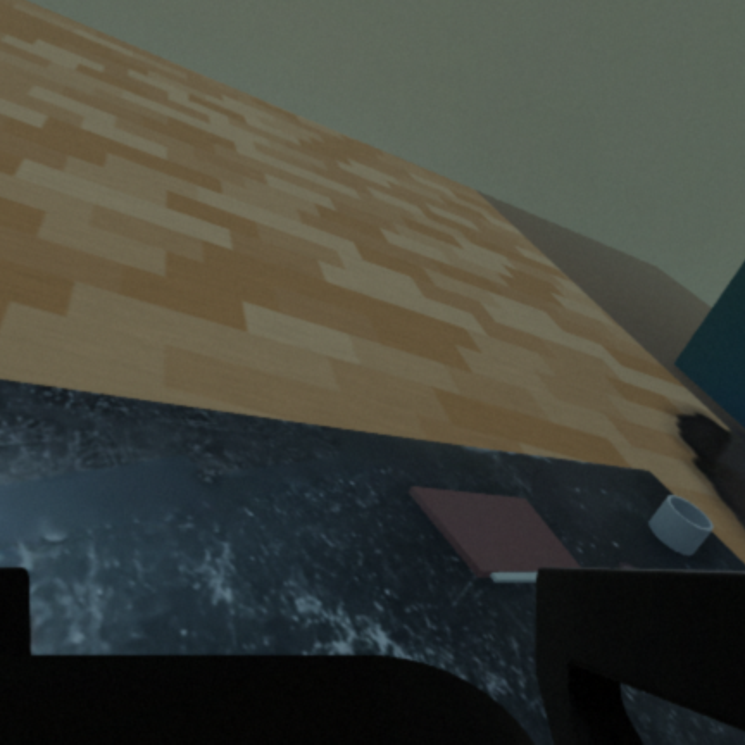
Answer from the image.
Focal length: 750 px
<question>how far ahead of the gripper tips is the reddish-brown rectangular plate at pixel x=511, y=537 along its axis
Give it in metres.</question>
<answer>Measured along the approach axis, the fingertips are short of the reddish-brown rectangular plate at pixel x=511, y=537 by 0.249 metres.</answer>
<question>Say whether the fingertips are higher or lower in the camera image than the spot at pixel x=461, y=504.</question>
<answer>In the camera image, the fingertips appear lower than the spot at pixel x=461, y=504.</answer>
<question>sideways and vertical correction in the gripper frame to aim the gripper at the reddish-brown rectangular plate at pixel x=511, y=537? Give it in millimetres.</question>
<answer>In gripper coordinates, pointing the fingers straight at the reddish-brown rectangular plate at pixel x=511, y=537 calls for a shift of 83 millimetres to the right and 78 millimetres down.</answer>
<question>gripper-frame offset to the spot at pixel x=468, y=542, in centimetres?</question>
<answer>In the end effector's own frame, reaching the spot at pixel x=468, y=542 takes a move of 6.0 centimetres to the right, 7.4 centimetres down and 23.0 centimetres forward.</answer>
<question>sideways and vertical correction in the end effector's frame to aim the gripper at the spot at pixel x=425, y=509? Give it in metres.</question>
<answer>In the gripper's frame, pointing the fingers straight at the spot at pixel x=425, y=509 calls for a shift of 0.042 metres to the right and 0.063 metres down.</answer>
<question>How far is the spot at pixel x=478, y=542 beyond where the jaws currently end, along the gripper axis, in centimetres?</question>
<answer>Looking down the gripper's axis, the fingertips are behind the spot at pixel x=478, y=542 by 23.4 centimetres.</answer>
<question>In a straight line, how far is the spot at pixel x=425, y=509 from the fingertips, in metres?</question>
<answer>The distance from the fingertips to the spot at pixel x=425, y=509 is 0.254 metres.</answer>
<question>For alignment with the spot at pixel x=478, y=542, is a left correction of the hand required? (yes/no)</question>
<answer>No.</answer>
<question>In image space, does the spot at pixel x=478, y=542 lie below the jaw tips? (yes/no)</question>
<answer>No.</answer>
